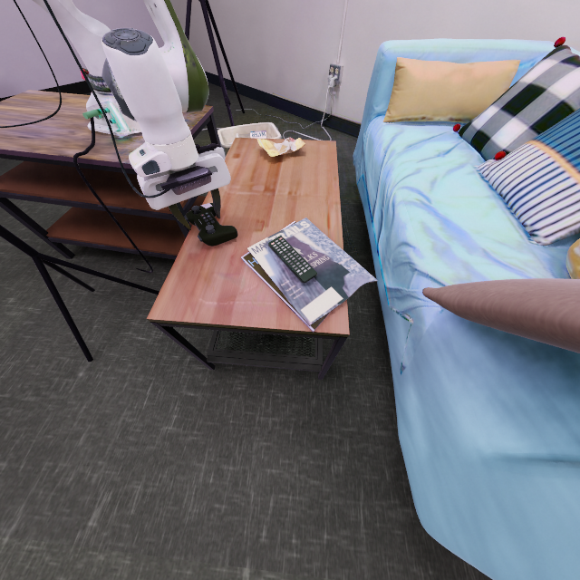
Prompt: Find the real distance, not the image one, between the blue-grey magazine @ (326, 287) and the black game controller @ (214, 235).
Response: 327 mm

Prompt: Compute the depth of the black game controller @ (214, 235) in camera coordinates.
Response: 580 mm

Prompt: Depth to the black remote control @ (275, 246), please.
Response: 569 mm

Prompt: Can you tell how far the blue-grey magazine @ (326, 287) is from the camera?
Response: 519 mm

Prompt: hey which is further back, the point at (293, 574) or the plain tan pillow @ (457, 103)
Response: the plain tan pillow @ (457, 103)

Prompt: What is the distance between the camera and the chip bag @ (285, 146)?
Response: 862 mm

